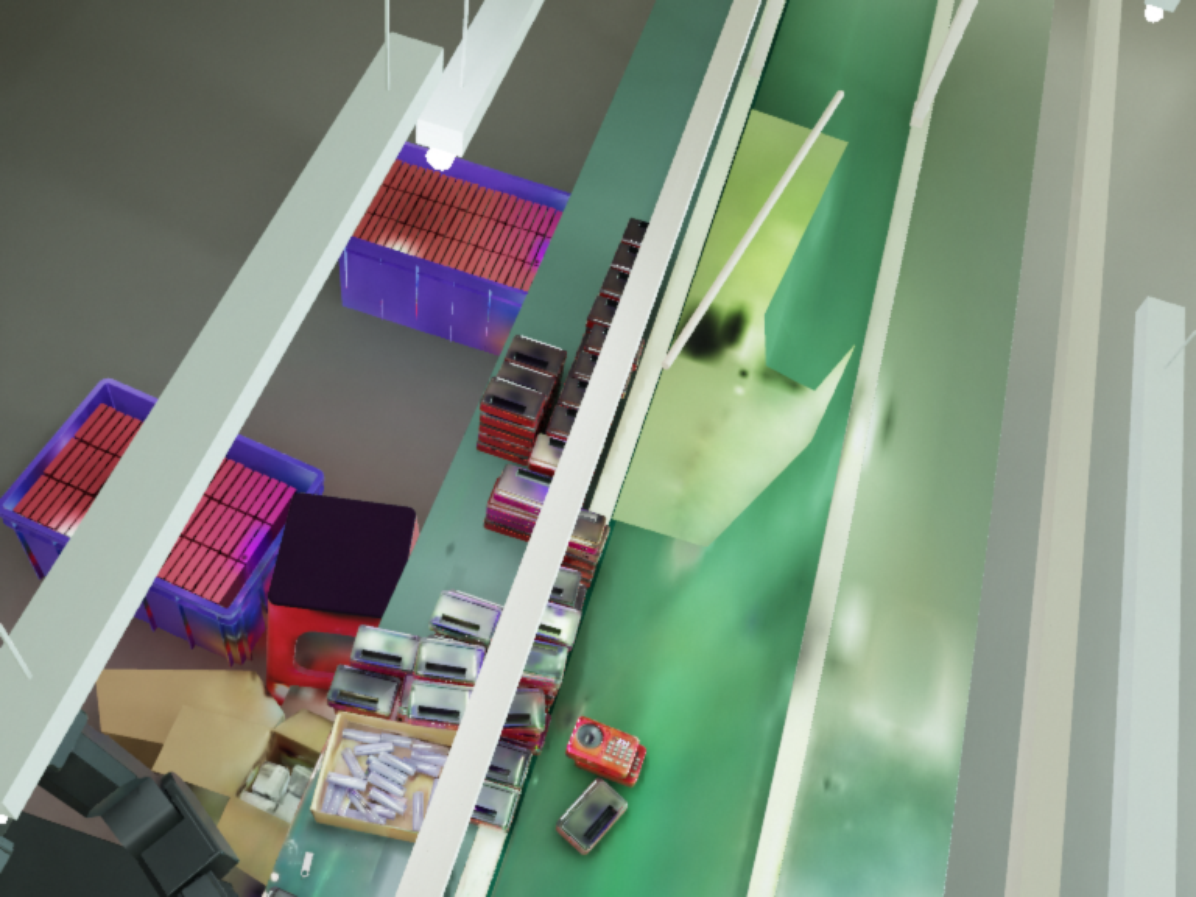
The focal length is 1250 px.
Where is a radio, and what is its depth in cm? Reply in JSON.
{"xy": [611, 757], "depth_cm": 212.3}
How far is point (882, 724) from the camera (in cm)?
228.9
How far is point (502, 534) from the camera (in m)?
2.403
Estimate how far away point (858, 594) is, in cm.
243.6
